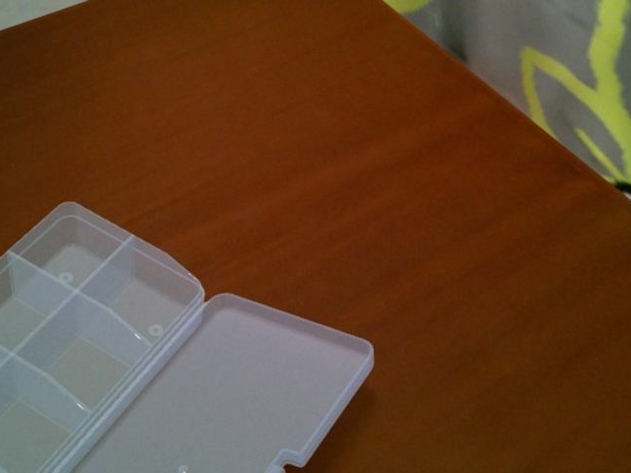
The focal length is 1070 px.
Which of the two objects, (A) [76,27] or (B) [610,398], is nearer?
(B) [610,398]

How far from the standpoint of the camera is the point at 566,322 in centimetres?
43.5

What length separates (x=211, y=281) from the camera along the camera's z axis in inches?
16.78

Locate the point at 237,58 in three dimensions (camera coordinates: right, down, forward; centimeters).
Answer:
(-3.8, -8.6, 51.9)

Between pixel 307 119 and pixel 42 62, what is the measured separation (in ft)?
0.413

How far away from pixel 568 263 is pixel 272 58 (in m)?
0.175

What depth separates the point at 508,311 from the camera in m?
0.435

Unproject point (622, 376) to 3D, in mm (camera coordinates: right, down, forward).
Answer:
(121, 55, 420)

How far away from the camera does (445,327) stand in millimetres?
425

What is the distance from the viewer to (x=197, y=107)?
493mm

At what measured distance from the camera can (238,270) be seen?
432 mm

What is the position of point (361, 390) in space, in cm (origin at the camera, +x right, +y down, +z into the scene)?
(1.7, 5.8, 40.0)

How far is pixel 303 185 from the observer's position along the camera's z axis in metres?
0.468

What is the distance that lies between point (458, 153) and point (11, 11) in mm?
1343

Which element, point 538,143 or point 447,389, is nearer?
point 447,389

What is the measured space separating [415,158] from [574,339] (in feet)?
0.372

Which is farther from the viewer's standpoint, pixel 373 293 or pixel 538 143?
pixel 538 143

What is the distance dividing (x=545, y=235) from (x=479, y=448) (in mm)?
117

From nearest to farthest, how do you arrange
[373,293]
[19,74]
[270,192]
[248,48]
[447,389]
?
[447,389], [373,293], [270,192], [19,74], [248,48]

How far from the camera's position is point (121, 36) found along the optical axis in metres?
0.519

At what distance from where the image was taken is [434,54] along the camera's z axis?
54.1 centimetres

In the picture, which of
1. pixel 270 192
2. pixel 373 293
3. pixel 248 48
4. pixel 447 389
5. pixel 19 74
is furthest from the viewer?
pixel 248 48

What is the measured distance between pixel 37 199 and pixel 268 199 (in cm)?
9.6
